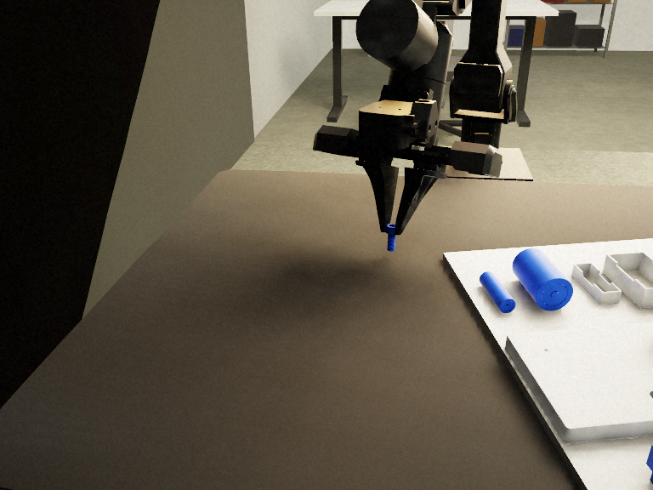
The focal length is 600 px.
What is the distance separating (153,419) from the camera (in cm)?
42.9

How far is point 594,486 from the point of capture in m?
0.362

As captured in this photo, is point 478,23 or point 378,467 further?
point 478,23

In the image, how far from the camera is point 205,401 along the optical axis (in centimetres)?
44.6

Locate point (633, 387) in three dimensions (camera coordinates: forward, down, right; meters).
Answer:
(0.420, 0.100, 0.214)

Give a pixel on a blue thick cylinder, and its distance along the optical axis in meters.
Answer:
(549, 293), 0.523 meters

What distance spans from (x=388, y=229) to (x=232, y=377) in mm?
239

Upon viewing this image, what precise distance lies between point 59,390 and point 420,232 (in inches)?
16.13

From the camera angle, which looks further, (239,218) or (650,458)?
(239,218)

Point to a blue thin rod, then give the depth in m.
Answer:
(488, 278), 0.556 m

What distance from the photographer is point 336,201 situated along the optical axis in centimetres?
78.0

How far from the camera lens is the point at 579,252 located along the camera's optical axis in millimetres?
628

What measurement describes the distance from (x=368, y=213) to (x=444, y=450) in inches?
15.30

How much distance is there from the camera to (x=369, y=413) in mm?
432

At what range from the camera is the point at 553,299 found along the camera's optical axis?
52.6 centimetres

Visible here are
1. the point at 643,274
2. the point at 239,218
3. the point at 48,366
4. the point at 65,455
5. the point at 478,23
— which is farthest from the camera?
the point at 478,23

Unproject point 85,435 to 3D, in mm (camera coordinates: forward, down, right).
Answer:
(416, 132, -167)

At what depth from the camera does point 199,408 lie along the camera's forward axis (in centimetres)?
43.9

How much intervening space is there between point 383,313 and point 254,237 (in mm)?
208
